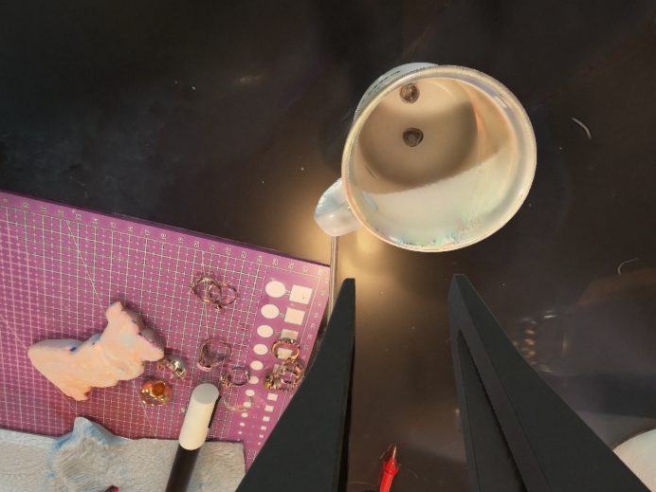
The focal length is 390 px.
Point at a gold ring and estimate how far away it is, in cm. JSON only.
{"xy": [157, 392], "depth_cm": 28.2}
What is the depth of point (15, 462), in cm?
31.3
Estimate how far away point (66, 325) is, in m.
0.27
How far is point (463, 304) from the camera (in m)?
0.10
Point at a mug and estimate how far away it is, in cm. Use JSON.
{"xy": [454, 159], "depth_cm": 22.6}
